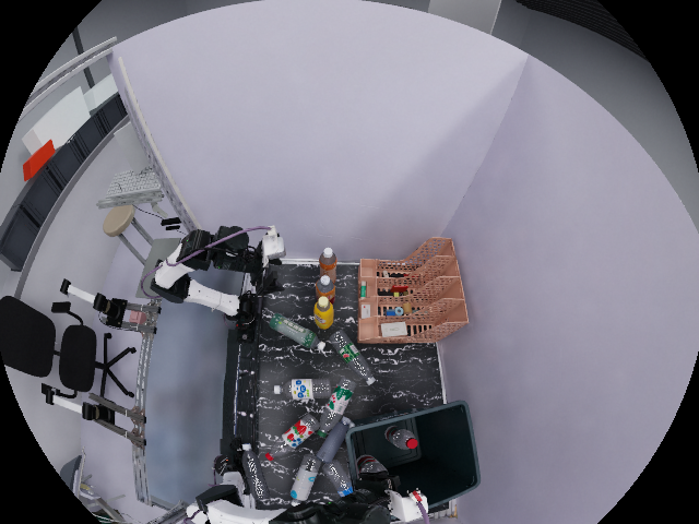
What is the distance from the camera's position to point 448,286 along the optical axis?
848mm

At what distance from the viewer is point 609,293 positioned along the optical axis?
0.26 metres

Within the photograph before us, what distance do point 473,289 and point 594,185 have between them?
50.3 cm

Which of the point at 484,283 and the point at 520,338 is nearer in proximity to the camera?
the point at 520,338

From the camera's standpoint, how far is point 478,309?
2.252 ft

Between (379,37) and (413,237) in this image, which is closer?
(379,37)

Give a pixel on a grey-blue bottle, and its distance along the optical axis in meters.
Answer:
(332, 449), 0.658 meters

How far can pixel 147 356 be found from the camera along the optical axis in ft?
2.56

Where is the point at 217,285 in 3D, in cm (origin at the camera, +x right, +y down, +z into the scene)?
(-57.5, 10.3, 97.9)

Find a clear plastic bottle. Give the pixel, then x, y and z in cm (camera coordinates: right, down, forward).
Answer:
(255, 483), at (-31.5, 73.7, 55.2)

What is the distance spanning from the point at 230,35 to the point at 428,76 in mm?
469

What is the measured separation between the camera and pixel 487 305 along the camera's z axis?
642 mm

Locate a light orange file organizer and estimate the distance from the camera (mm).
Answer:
(458, 310), 776 mm

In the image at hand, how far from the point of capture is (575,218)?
33.3cm

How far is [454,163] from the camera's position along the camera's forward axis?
0.67m

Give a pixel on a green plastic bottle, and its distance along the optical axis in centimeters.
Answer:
(308,337), 84.9 centimeters

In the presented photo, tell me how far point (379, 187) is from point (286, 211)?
0.34m

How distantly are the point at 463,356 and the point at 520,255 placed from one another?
1.388ft

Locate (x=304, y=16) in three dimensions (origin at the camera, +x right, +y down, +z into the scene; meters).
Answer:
(-0.095, -0.515, 0.334)

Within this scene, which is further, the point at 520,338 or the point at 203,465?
the point at 203,465

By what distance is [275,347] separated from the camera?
0.88m
